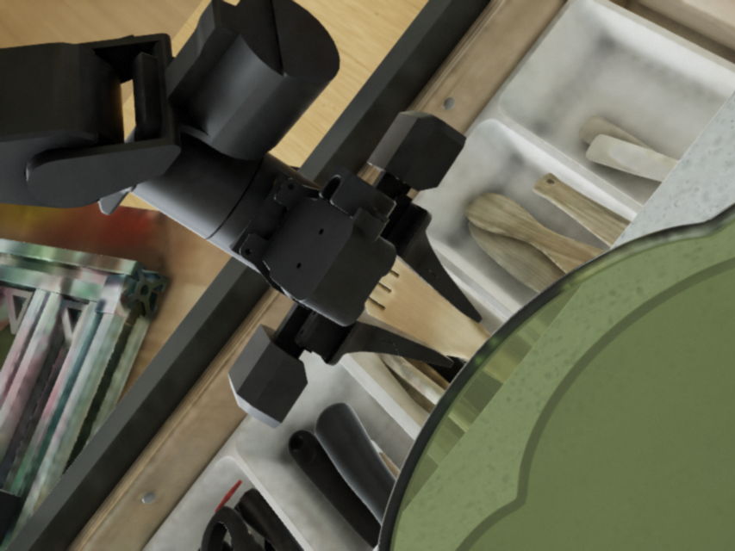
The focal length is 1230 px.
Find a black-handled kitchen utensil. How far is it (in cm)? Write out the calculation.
Position in the image: (351, 458)
Edges: (341, 474), (377, 451)
Size in pixels = sqrt((377 - 341)^2 + (474 - 451)^2) = 43 px
True size: about 2.7 cm
Depth = focal length * true size / size in pixels = 1230 * 2.7 / 43 = 77.2 cm
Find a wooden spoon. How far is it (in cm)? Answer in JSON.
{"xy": [575, 252], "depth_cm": 73.7}
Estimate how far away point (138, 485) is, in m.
0.797
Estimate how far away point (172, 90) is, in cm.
58.9
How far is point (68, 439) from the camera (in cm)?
94.6
